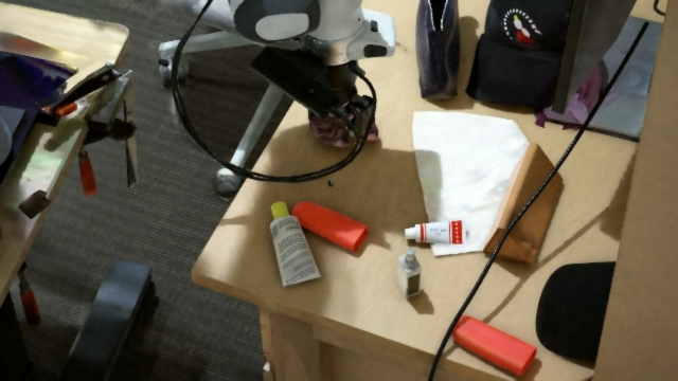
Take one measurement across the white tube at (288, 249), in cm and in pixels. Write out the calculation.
Physical size: about 4.4 cm
Edge pixels: (276, 253), (308, 245)
Size in the image = sqrt((308 - 276)^2 + (253 - 245)^2) = 33 px
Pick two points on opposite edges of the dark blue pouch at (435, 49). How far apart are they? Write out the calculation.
Physical size: about 7.0 cm
Edge pixels: (415, 49), (460, 49)
Size in the image = 460 - 415 = 45 px
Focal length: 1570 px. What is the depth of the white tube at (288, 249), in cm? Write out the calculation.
Distance from the camera = focal length * physical size / size in the image = 1570 * 4.4 / 33 = 209.3 cm
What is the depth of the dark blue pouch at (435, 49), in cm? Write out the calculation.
Distance from the camera = focal length * physical size / size in the image = 1570 * 7.0 / 45 = 244.2 cm
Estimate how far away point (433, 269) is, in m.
2.133
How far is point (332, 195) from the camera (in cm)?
221.9
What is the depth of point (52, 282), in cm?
308.4
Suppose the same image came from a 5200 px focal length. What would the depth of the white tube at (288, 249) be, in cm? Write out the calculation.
Distance from the camera = focal length * physical size / size in the image = 5200 * 4.4 / 33 = 693.3 cm
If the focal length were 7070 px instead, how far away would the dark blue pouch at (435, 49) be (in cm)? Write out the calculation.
Distance from the camera = focal length * physical size / size in the image = 7070 * 7.0 / 45 = 1099.8 cm
